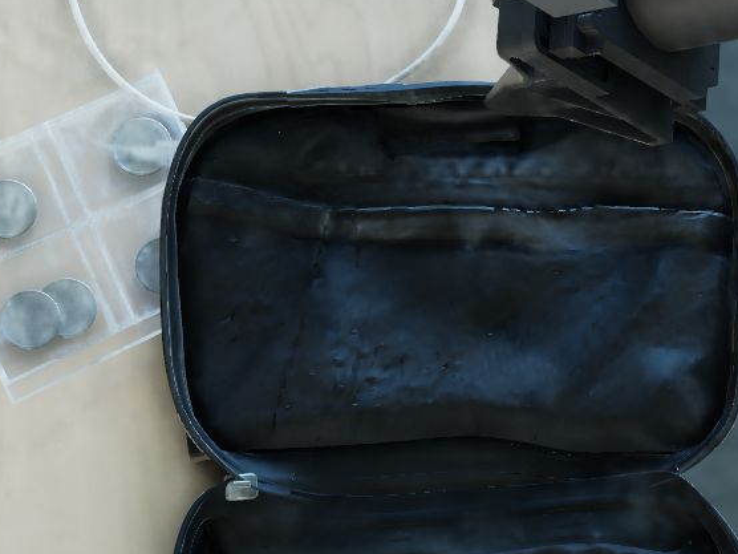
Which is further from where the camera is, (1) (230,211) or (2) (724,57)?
(2) (724,57)

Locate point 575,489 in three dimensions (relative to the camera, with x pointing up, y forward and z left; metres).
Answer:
(-0.081, 1.382, -0.079)

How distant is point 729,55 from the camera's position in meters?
2.266

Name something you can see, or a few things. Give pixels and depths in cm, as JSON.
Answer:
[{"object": "white charging cable", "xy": [77, 13], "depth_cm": 144.0}, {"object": "clear plastic packet", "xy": [33, 246], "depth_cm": 142.0}]

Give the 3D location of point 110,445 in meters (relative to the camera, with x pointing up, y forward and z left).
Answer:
(-0.065, 1.400, 0.100)

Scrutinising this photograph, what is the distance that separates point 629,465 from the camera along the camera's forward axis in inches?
54.57

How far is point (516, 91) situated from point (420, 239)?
95 millimetres

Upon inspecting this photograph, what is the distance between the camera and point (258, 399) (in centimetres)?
138.7

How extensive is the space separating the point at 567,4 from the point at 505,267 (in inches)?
8.69

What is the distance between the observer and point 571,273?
140.3 cm

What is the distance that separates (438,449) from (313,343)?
0.063m

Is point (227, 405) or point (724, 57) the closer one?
point (227, 405)

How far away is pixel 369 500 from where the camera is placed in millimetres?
1381

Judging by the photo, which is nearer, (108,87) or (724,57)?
(108,87)

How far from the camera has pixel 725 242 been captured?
1.408 m

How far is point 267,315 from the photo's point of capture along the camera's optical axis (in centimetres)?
139.7

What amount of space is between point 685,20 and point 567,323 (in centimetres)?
18.2

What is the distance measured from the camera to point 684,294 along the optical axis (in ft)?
4.584
